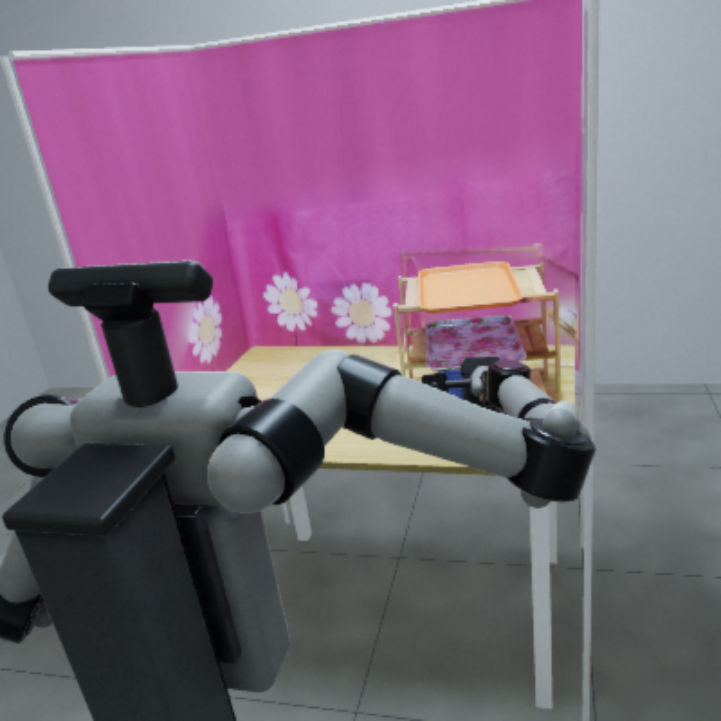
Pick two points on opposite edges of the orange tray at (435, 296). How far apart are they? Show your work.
Actual size ≈ 22.7 cm
Edge pixels: (418, 292), (516, 282)
Size in pixels = sqrt((516 - 418)^2 + (292 - 282)^2) = 99 px
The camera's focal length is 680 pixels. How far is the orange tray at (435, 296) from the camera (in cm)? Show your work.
Distance = focal length * actual size / size in pixels = 680 * 22.7 / 99 = 155.9 cm
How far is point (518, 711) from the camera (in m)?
1.720
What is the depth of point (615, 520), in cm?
234.2
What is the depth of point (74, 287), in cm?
70.5
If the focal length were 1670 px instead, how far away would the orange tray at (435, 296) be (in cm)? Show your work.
Distance = focal length * actual size / size in pixels = 1670 * 22.7 / 99 = 382.9 cm
